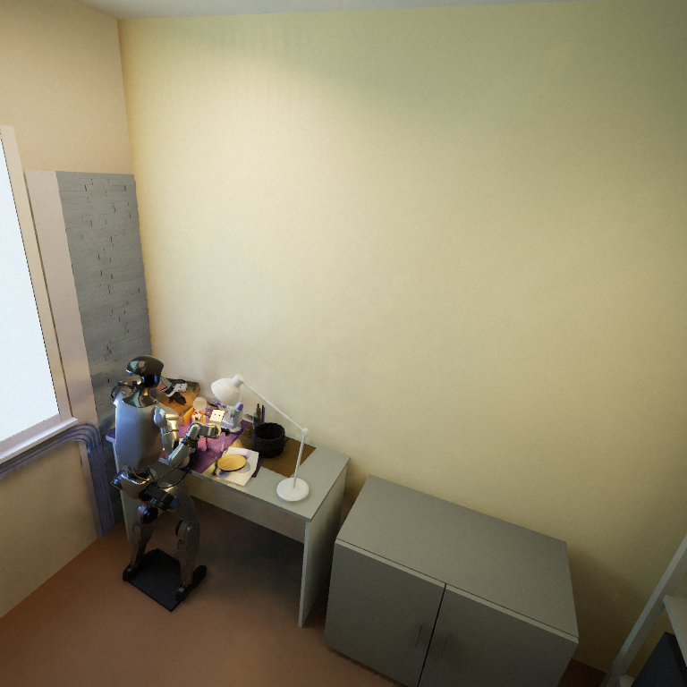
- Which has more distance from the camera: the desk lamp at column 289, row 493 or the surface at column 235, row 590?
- the surface at column 235, row 590
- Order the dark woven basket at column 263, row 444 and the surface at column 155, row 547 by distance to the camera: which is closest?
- the dark woven basket at column 263, row 444
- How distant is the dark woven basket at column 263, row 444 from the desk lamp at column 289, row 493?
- 1.0 feet
